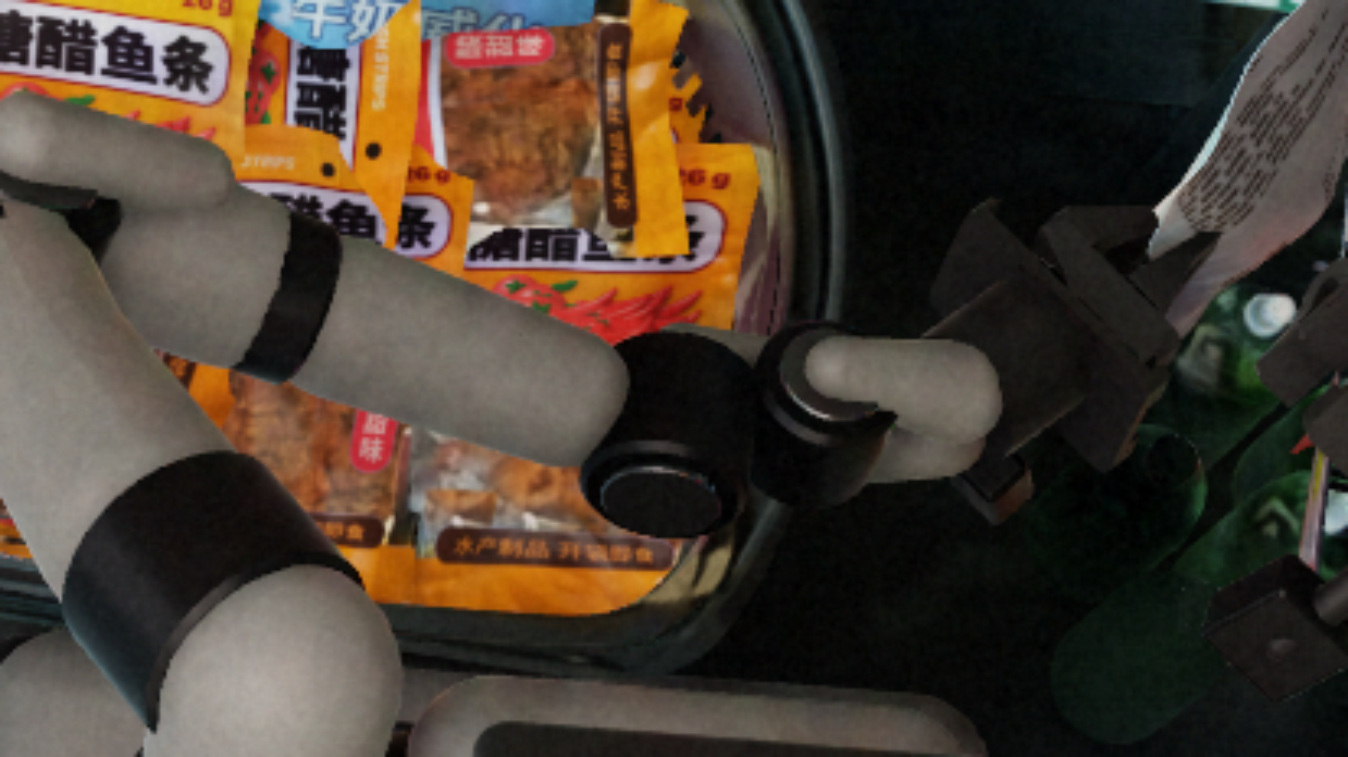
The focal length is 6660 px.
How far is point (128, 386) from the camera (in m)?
2.303
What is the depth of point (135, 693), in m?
2.239
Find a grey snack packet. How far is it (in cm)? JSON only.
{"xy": [1271, 145], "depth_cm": 264.5}
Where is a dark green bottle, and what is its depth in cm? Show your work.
Location: (1157, 634)
Opposite edges: (1100, 604), (1184, 704)
Size in pixels = √((1184 - 1100)² + (704 - 604)²) = 131 px
True size ≈ 6.3 cm
Distance = focal length × true size / size in pixels = 6660 × 6.3 / 131 = 320.3 cm
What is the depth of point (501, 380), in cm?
249.2
